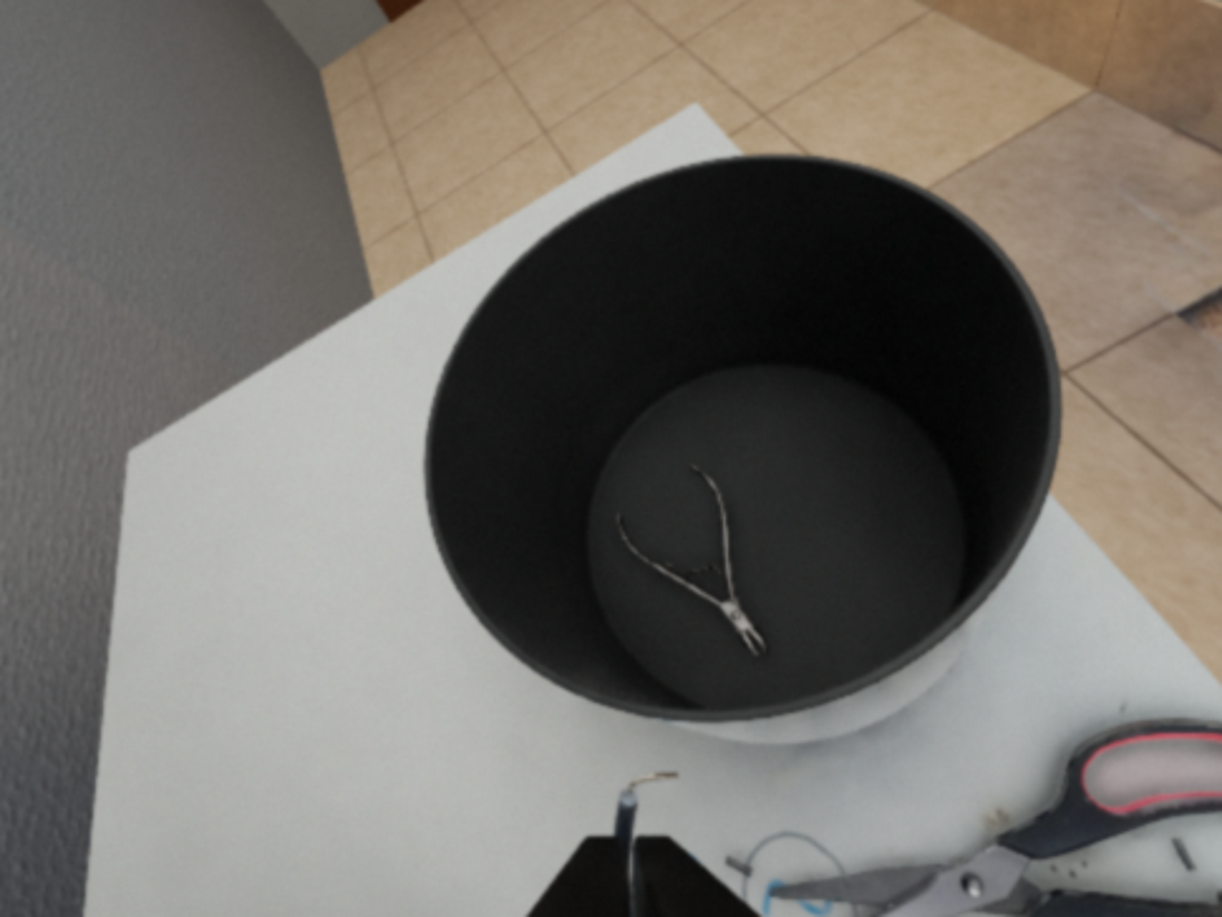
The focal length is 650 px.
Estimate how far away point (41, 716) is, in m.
0.497
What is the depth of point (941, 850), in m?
0.249
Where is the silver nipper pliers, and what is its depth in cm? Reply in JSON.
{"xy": [739, 623], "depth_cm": 30.8}
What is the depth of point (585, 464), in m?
0.370
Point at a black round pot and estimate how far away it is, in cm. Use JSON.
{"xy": [857, 560], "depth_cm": 30.6}
